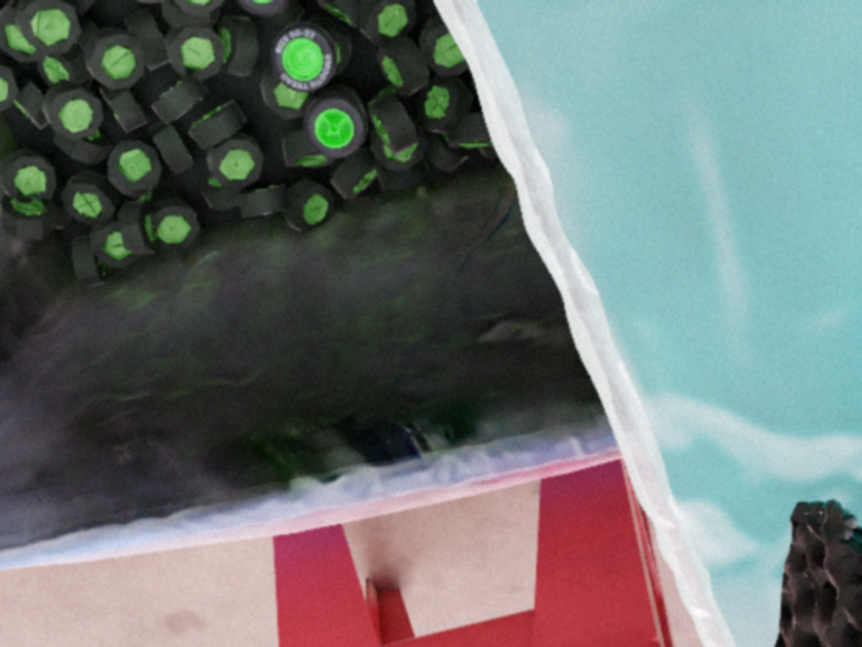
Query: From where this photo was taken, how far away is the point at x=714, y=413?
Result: 16.9 cm.
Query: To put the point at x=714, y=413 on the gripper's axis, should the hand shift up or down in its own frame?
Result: Down.
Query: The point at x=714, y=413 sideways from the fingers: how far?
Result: Right: 6.5 cm.
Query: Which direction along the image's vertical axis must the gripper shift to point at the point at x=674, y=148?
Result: Up.
